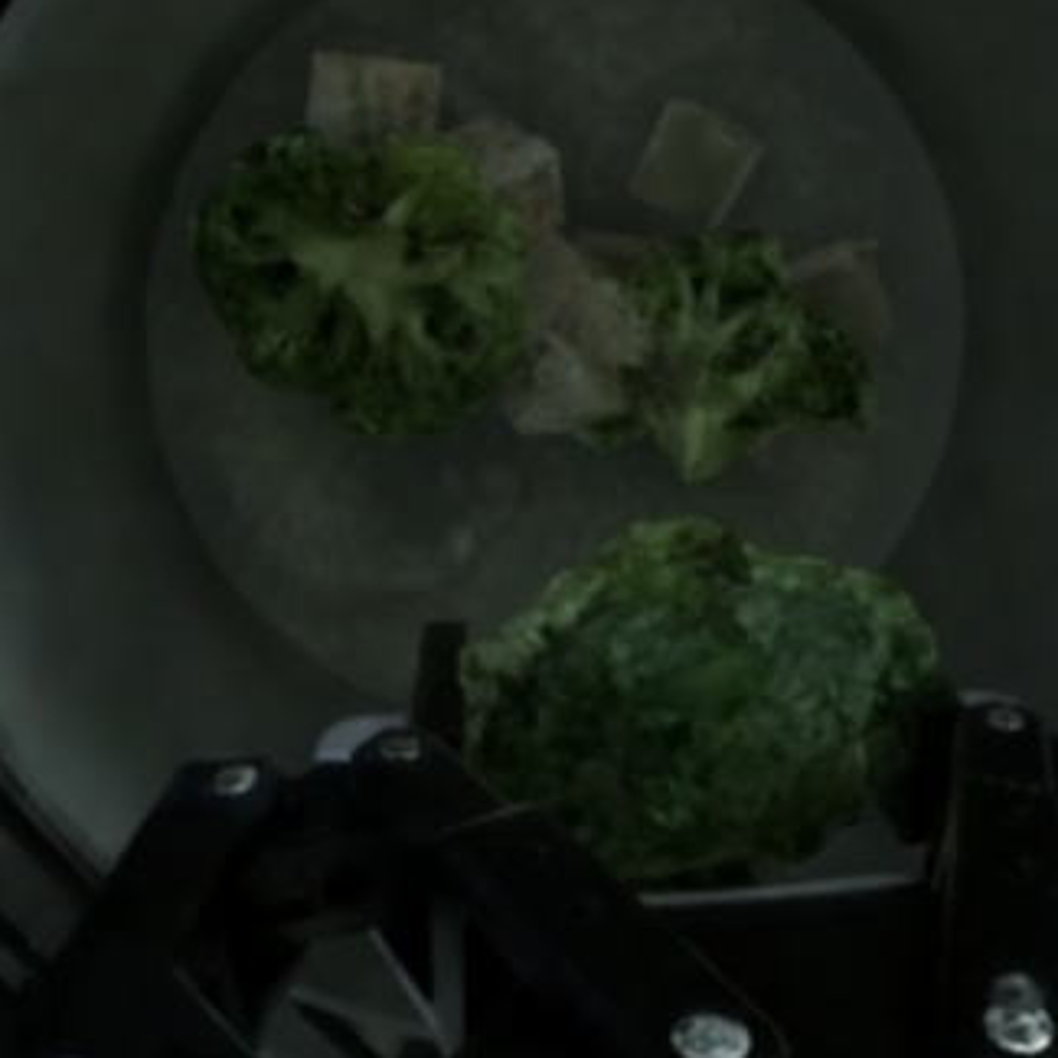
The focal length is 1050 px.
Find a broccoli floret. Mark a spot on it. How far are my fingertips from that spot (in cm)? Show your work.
Where the fingertips would meet: pixel (651, 655), depth ≈ 17.2 cm
Broccoli floret: pixel (318, 269), depth ≈ 17.5 cm
Ahead = object depth - fingertip depth = 17.5 - 17.2 = 0.3 cm
Right of the fingertips ≈ -5.7 cm
Down from the fingertips ≈ -6.6 cm
Total distance = √(ahead² + right² + down²) = √(0.3² + (-5.7)² + (-6.6)²) = 8.7 cm
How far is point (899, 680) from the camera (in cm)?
13.6
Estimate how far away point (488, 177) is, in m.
0.184
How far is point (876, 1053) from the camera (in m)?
0.076
